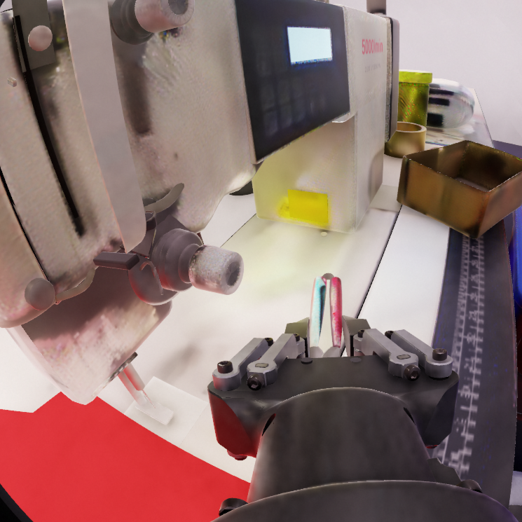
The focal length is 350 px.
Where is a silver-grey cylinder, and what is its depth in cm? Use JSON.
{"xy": [227, 273], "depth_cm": 11.9}
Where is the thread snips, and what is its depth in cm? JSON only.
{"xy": [321, 284], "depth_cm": 25.2}
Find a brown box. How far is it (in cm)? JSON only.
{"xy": [495, 176], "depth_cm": 42.7}
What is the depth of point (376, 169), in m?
0.408
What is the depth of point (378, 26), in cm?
29.9
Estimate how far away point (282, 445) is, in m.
0.073
